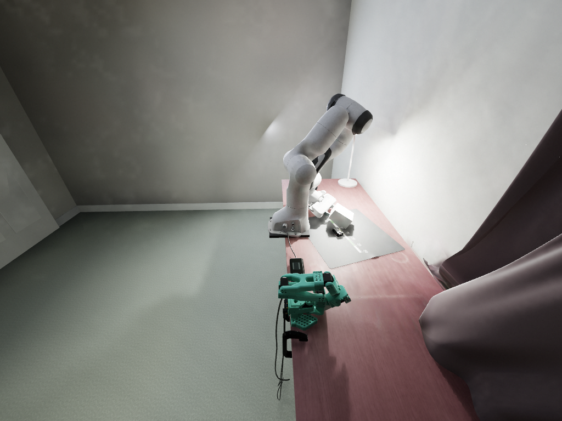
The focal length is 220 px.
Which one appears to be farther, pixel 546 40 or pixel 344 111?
pixel 344 111

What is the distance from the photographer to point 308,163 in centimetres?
91.8

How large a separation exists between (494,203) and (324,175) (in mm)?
2031

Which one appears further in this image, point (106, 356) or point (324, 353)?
point (106, 356)

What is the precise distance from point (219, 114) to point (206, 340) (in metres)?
2.010

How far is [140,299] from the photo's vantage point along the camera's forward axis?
5.591ft

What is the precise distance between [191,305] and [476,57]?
6.540 feet

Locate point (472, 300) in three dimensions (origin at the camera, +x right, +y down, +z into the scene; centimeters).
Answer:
(50.2, 23.5, 58.8)

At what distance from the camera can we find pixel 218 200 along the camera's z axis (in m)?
2.801

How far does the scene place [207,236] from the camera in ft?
7.778

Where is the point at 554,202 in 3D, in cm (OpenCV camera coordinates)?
(62.0, -1.8, 50.9)

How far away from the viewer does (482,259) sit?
27.27 inches

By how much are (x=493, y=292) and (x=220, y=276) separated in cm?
173.6

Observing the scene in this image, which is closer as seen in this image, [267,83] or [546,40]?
[546,40]

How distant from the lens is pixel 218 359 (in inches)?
52.71

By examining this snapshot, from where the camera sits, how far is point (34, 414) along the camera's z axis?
3.698 feet

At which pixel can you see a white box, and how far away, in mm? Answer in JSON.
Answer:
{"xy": [341, 216], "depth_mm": 1157}

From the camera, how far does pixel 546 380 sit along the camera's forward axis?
0.432 m
